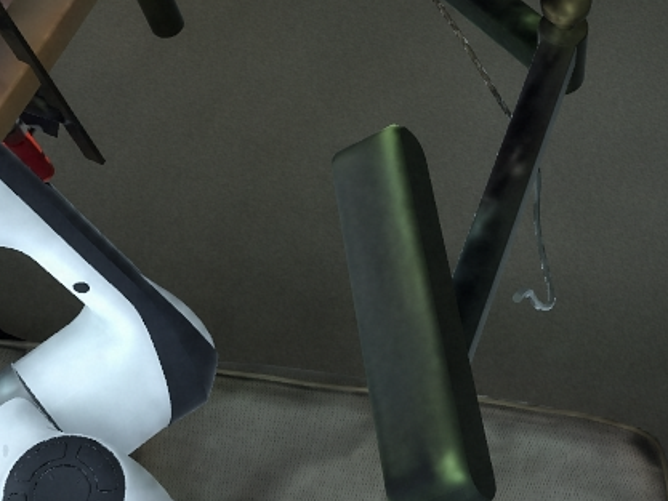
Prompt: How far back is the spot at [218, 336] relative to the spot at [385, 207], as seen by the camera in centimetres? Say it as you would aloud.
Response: One hundred nineteen centimetres.

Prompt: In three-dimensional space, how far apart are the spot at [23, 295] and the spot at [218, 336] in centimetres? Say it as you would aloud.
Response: Thirty-two centimetres.

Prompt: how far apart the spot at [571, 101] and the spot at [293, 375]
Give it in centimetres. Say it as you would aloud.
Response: Eighty-five centimetres.

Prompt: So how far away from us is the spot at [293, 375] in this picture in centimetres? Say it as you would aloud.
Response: One hundred eleven centimetres.

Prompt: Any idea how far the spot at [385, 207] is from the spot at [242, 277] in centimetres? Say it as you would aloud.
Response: One hundred twenty-four centimetres.

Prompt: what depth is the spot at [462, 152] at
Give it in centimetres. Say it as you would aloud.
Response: One hundred seventy-four centimetres.

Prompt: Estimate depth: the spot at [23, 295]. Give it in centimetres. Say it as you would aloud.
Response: One hundred seventy-four centimetres.

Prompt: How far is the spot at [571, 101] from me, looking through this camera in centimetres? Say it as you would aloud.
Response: One hundred seventy-five centimetres.

